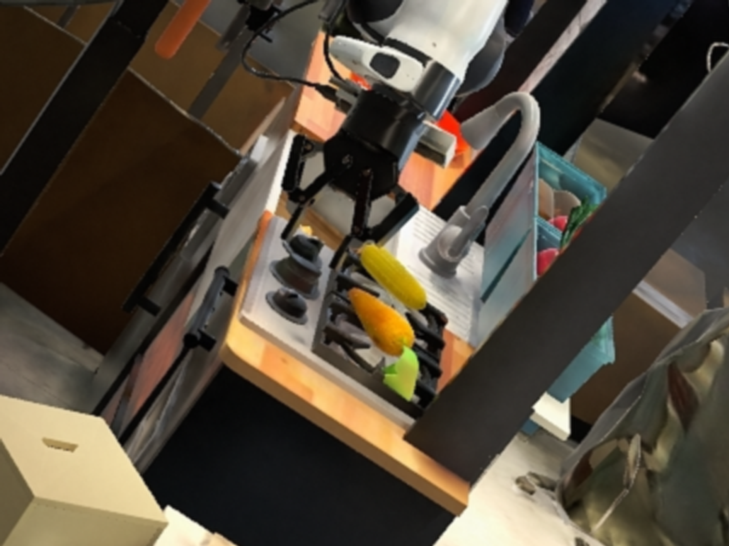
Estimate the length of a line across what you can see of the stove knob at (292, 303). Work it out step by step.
True size ≈ 3.5 cm
Endpoints: (276, 292), (306, 312)
Apparent size = √((306 - 276)² + (312 - 292)²) = 36 px
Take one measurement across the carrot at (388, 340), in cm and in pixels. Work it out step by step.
True size ≈ 4.0 cm
Endpoints: (376, 346), (413, 331)
Apparent size = √((413 - 376)² + (346 - 331)²) = 40 px
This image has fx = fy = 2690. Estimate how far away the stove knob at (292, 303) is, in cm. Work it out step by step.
Distance = focal length · true size / apparent size = 2690 · 3.5 / 36 = 261.5 cm
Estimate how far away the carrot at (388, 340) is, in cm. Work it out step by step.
Distance = focal length · true size / apparent size = 2690 · 4.0 / 40 = 269.0 cm
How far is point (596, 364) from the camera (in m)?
2.630
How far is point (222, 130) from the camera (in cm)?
399.8
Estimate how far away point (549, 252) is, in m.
2.802
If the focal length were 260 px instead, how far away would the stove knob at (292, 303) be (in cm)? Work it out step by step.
Distance = focal length · true size / apparent size = 260 · 3.5 / 36 = 25.3 cm
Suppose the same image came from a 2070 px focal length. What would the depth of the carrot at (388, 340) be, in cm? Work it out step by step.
Distance = focal length · true size / apparent size = 2070 · 4.0 / 40 = 207.0 cm
